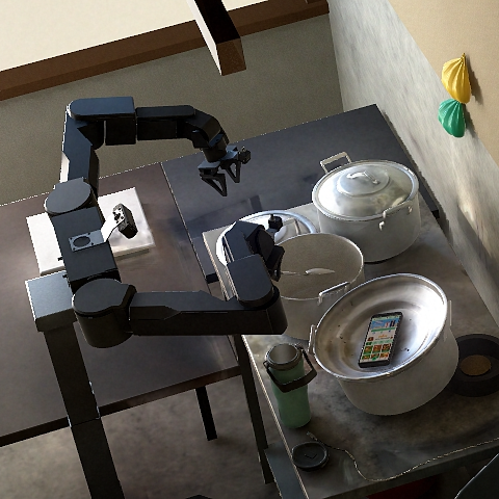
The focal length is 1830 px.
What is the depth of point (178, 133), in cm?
468.9
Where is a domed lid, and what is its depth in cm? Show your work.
Position in the image: (373, 187)
Edges: (312, 201), (417, 180)
Size in pixels = sqrt((417 - 312)^2 + (201 - 180)^2) = 107 px
Physical size ≈ 27.3 cm
Distance = focal length * physical size / size in pixels = 1830 * 27.3 / 107 = 466.9 cm
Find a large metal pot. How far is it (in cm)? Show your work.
Position in the image: (416, 381)
Edges: (354, 405), (455, 339)
Size in pixels = sqrt((455 - 354)^2 + (405 - 339)^2) = 121 px
Physical size ≈ 28.0 cm
Distance = focal length * physical size / size in pixels = 1830 * 28.0 / 121 = 423.5 cm
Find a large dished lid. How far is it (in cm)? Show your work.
Position in the image: (339, 356)
Edges: (317, 359), (445, 295)
Size in pixels = sqrt((445 - 317)^2 + (359 - 295)^2) = 143 px
Physical size ≈ 33.5 cm
Distance = focal length * physical size / size in pixels = 1830 * 33.5 / 143 = 428.7 cm
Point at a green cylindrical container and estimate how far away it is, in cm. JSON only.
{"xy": [280, 368], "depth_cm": 417.2}
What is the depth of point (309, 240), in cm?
464.6
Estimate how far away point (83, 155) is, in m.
4.482
